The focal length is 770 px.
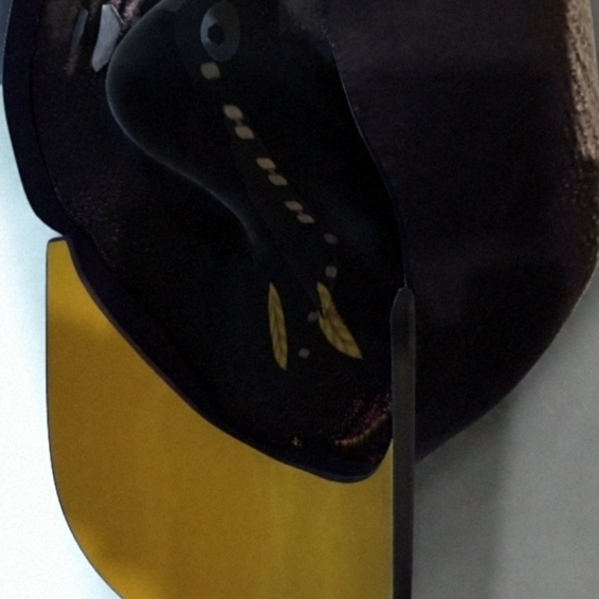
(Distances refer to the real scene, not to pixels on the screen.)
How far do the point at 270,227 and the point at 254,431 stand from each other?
6.2cm

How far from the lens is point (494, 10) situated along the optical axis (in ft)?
0.451

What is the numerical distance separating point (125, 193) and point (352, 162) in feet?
0.395

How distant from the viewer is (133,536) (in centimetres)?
26.1

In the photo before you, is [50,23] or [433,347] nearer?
[433,347]

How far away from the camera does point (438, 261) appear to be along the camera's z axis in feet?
0.452

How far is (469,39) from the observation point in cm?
13.8

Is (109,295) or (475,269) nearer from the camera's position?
(475,269)

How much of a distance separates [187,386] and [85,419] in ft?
0.134

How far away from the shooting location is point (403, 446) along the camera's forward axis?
132 mm

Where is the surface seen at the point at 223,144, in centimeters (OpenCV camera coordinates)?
(-1.9, -3.8, 18.8)

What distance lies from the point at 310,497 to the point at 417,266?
9.7cm

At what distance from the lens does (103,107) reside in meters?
0.254

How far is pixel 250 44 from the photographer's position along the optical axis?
161 mm

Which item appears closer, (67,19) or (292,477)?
(292,477)

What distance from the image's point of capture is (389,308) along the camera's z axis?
19.7 centimetres

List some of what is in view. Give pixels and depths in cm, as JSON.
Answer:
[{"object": "black cap", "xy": [318, 83], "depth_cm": 15.9}]

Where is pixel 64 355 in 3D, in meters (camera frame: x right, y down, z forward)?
(-0.078, 0.018, 0.261)
